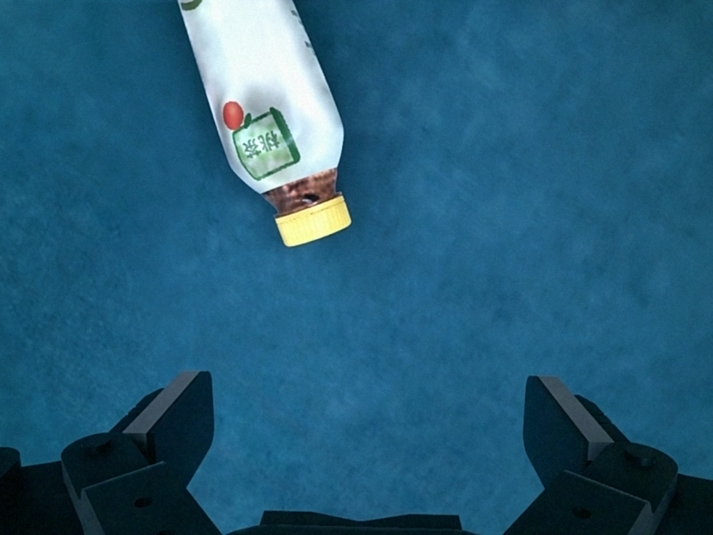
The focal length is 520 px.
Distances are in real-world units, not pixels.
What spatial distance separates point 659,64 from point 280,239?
25.6 cm

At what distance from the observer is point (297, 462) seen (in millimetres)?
366

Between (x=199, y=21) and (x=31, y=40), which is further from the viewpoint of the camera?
(x=31, y=40)

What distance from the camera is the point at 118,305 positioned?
34.6 cm

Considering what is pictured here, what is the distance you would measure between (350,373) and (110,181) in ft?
0.65

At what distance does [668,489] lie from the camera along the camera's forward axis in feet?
0.28

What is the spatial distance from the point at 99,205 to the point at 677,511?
339 millimetres

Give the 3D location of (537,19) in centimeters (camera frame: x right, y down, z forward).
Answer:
(10.8, -14.8, 31.2)

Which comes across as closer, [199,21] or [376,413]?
[199,21]

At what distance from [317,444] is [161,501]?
0.30m

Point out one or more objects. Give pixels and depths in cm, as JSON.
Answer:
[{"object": "white bottle", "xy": [237, 70], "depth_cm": 25.7}]

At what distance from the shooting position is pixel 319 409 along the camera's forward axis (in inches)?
14.11

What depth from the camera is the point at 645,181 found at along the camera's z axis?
12.97 inches

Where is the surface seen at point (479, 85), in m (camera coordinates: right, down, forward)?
(0.075, -0.111, 0.319)

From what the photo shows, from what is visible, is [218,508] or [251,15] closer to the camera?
[251,15]

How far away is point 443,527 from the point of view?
8.0 centimetres

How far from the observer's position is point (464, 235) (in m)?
0.34

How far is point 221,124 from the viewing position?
0.27 m
